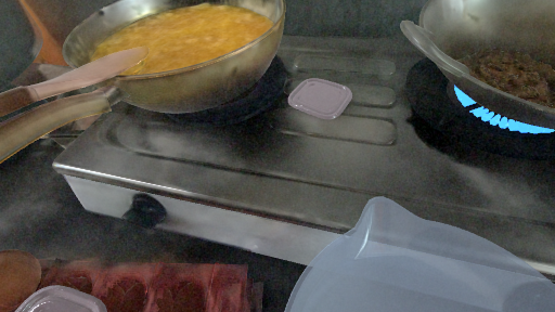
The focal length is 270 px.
Looking at this photo, what's the depth of the clear lid near (x=323, y=100)? Roughly is fine.
0.39 meters or so.
Can you tell me which is farther away, the red egg tray near (x=147, y=273) or the frying pan near (x=180, y=92)?
It's the frying pan.
How far does the camera sit from the surface at (x=485, y=90)? Roughly is fine.
0.24 meters.
Depth check: which is nearer the camera, the spatula near (x=107, y=72) or the brown minced meat near (x=486, y=55)?
The spatula, by the look of it.
What's the range from the camera to the surface at (x=33, y=75)? Roughly is fine.
The surface at (x=33, y=75) sits about 0.73 meters away.
Need depth of the surface at (x=368, y=90) from the camera. Roughly is fine.
It's roughly 0.40 meters from the lens.
camera to the surface at (x=499, y=197) distance pls
Roughly is fine.
It's about 0.27 meters away.
Straight-line distance, the brown minced meat near (x=486, y=55) to the frying pan near (x=180, y=92)? Roughly is fine.
Estimated: 0.38 meters.
